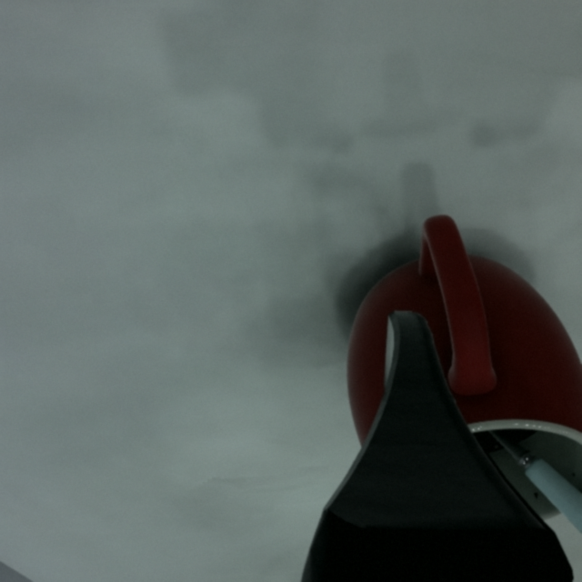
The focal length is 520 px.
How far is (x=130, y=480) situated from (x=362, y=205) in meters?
0.26

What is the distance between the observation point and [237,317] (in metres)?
0.25

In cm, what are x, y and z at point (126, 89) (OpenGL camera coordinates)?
(-5.6, 6.9, -18.0)

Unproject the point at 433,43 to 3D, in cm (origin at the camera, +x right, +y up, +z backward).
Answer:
(4.6, 8.0, -16.8)

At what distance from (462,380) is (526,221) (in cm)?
8.8

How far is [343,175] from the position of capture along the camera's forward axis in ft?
0.66

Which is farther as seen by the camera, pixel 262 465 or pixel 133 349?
pixel 262 465

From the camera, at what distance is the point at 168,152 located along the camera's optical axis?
0.20 meters

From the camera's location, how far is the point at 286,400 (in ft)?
0.97

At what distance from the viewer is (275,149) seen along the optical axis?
0.635 feet

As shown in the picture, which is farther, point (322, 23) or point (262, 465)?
point (262, 465)

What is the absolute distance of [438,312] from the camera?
0.18 m

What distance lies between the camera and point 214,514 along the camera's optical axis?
391mm

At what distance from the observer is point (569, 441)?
19.5cm

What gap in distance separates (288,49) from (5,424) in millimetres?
276

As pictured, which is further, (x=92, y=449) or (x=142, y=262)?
(x=92, y=449)

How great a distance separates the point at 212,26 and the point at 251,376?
175 mm
